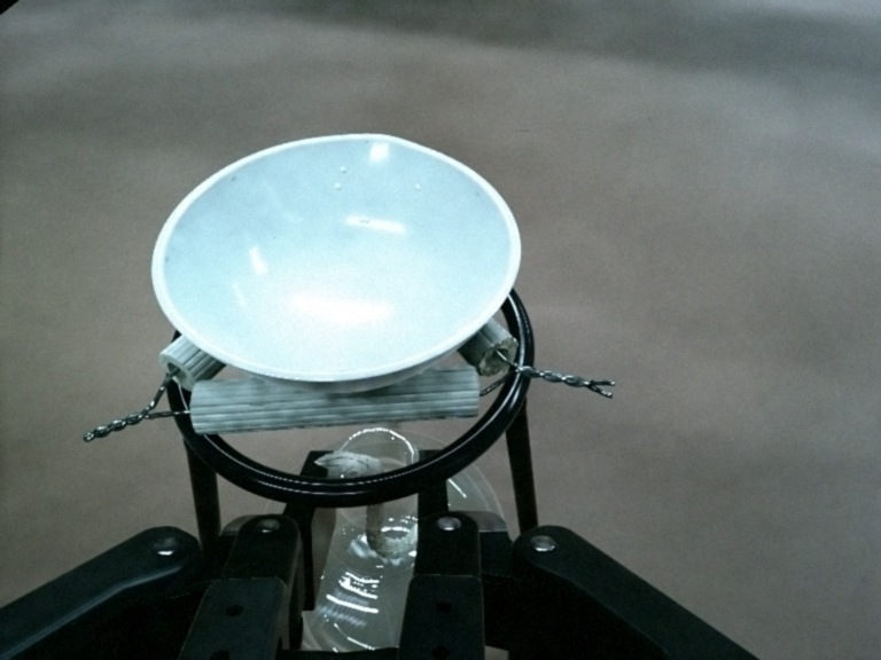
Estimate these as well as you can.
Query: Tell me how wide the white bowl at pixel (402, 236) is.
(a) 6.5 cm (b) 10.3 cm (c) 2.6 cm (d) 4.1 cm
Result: a
